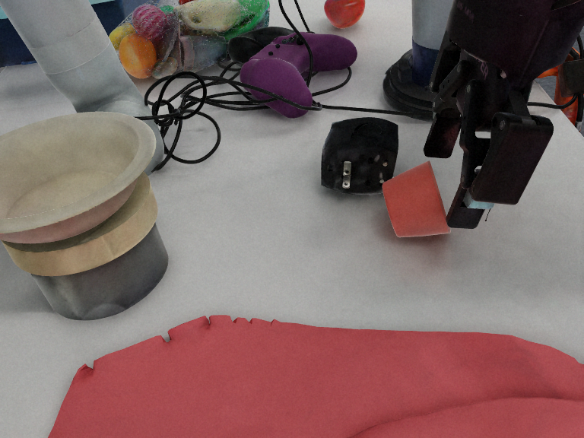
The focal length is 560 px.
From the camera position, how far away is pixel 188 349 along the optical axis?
1.274ft

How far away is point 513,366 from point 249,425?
0.160m

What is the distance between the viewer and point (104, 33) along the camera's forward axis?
536mm

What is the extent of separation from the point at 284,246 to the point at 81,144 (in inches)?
7.44

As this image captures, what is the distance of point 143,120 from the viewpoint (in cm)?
57.6

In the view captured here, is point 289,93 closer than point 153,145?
No

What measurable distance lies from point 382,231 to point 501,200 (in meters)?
0.133

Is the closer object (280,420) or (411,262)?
(280,420)

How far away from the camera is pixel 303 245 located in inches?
18.34

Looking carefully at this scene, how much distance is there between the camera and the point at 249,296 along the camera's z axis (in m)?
0.430

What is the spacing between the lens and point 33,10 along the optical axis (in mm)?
481

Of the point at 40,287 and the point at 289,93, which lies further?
the point at 289,93

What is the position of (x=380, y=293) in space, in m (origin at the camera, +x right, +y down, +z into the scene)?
(0.064, 0.054, 0.410)

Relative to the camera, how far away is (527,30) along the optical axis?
0.306 meters

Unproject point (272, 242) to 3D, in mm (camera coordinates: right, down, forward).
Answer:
(-16, 20, 476)

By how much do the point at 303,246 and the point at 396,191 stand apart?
9.0cm

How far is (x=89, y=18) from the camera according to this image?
0.514 metres
